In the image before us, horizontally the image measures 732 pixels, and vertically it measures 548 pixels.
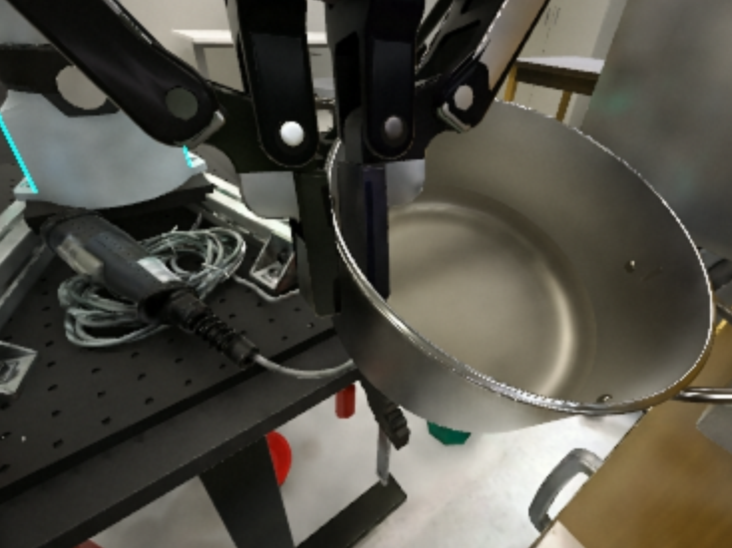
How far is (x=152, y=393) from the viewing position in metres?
0.260

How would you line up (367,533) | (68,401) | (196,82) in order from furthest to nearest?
(367,533), (68,401), (196,82)

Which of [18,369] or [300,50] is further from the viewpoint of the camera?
[18,369]

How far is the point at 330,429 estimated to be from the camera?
3.283 ft

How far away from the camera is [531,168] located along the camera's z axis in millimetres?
166

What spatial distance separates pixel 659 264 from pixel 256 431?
0.255 metres

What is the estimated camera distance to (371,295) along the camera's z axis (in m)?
0.085

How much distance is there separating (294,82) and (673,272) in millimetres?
139

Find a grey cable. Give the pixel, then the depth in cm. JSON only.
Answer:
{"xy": [186, 240], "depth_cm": 37.4}

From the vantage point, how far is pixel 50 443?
0.756ft

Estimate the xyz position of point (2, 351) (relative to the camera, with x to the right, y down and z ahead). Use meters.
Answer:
(-0.259, 0.056, 0.270)

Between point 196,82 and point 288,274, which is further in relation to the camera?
point 288,274

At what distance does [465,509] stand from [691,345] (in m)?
0.930

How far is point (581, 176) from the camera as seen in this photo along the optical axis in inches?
6.06

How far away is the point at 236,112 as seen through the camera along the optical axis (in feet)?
0.238

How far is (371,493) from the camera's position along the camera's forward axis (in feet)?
2.747

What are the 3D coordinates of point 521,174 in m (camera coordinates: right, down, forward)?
(0.076, -0.048, 0.170)

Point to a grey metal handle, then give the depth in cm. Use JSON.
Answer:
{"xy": [579, 459], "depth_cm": 34.0}

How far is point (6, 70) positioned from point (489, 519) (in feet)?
3.541
